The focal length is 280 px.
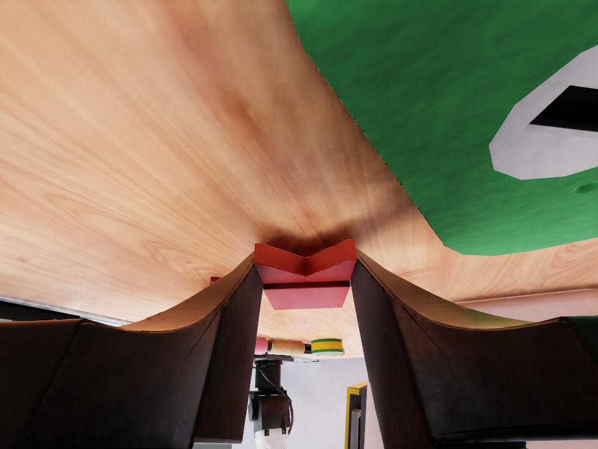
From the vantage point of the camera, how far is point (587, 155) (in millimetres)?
70

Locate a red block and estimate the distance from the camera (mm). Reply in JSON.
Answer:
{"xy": [330, 270], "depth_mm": 130}

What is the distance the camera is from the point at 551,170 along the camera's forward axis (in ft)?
0.25

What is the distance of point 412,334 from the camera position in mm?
71

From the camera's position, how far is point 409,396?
2.96 inches

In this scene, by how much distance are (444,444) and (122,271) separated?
7.16 inches

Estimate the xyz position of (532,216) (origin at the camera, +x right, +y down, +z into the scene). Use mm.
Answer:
(80, -3, 97)

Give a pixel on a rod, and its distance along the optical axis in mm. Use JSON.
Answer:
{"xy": [293, 348], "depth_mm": 465}

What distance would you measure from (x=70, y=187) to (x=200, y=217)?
4.5 centimetres

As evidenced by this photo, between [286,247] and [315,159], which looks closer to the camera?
[315,159]

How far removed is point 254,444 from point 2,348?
3.730 feet

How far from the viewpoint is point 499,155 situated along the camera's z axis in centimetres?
7.0

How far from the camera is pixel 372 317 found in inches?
4.12

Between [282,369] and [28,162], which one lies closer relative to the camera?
[28,162]

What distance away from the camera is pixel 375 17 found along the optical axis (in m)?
0.04

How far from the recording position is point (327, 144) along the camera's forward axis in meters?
0.08

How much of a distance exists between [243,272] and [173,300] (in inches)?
6.45

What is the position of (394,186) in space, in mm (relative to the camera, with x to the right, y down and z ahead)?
(35, -14, 103)

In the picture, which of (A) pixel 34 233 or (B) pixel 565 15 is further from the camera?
(A) pixel 34 233
